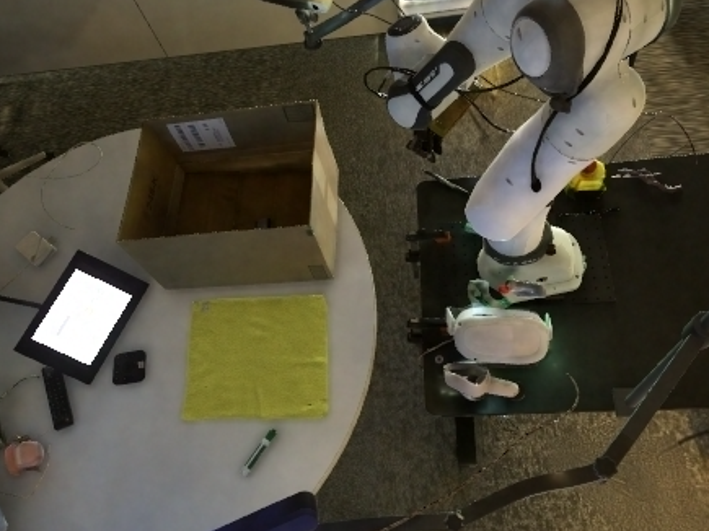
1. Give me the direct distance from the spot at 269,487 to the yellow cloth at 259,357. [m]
0.31
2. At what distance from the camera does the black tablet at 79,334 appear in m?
1.52
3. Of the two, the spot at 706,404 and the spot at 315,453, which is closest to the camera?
spot at 706,404
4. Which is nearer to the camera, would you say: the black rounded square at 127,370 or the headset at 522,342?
headset
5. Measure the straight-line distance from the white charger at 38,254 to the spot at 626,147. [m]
2.19
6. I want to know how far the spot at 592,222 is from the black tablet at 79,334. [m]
1.30
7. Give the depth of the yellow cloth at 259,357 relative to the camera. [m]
1.47
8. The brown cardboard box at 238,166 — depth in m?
1.72
